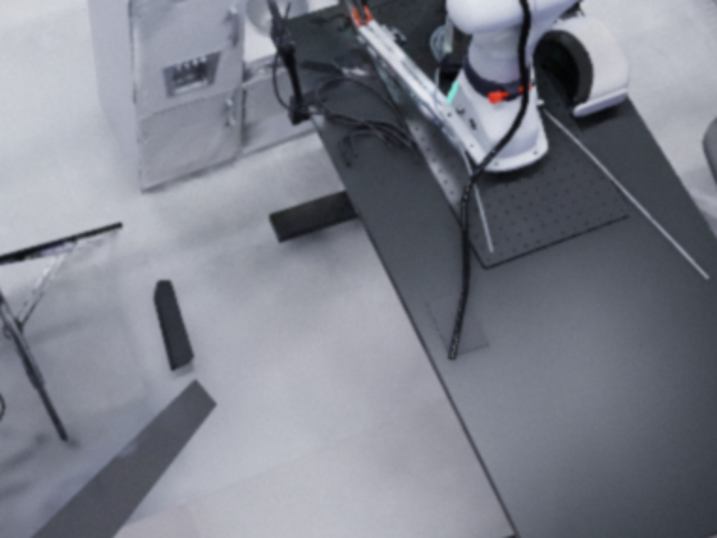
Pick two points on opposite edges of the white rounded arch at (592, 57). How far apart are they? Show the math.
Physical span: about 13.5 cm
Endpoints: (559, 79), (618, 42)
Span in the image = sqrt((618 - 559)^2 + (79 - 42)^2) = 70 px
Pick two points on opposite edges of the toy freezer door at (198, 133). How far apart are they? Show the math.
Physical span: about 25.1 cm
Endpoints: (139, 154), (240, 120)
Span in the image = sqrt((240 - 139)^2 + (154 - 120)^2) = 107 px
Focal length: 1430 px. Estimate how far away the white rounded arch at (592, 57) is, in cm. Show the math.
Distance from the camera = focal length * physical span / span in the image = 1430 * 13.5 / 70 = 275.8 cm
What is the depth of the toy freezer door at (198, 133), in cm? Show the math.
Distance from the camera = focal length * physical span / span in the image = 1430 * 25.1 / 107 = 335.4 cm
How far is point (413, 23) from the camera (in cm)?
282.9
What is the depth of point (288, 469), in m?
3.163
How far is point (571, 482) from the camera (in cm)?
240.2
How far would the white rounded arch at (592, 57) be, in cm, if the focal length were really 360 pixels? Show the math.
Distance from the camera = focal length * physical span / span in the image = 360 * 13.5 / 70 = 69.4 cm
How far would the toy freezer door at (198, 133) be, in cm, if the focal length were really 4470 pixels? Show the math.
Distance from the camera = focal length * physical span / span in the image = 4470 * 25.1 / 107 = 1048.6 cm
